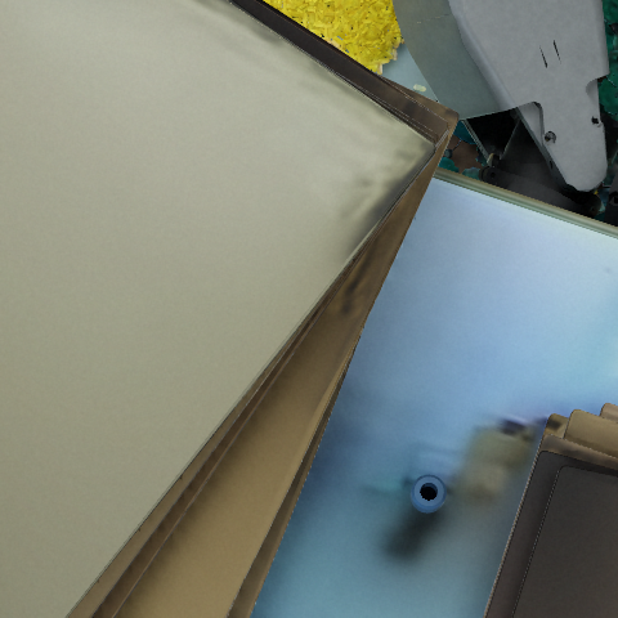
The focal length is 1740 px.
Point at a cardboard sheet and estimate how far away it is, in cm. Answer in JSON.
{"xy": [129, 555], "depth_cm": 53.2}
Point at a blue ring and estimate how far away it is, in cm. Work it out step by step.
Position in the image: (424, 500)
Edge pixels: (422, 512), (434, 475)
Size in the image = sqrt((434 - 422)^2 + (512 - 475)^2) = 39 px
Real size: about 1.3 cm
Distance from the camera = focal length * real size / size in the image = 1740 * 1.3 / 39 = 58.0 cm
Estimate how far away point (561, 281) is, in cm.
61.8
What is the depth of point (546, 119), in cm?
93.9
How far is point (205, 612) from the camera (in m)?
0.544
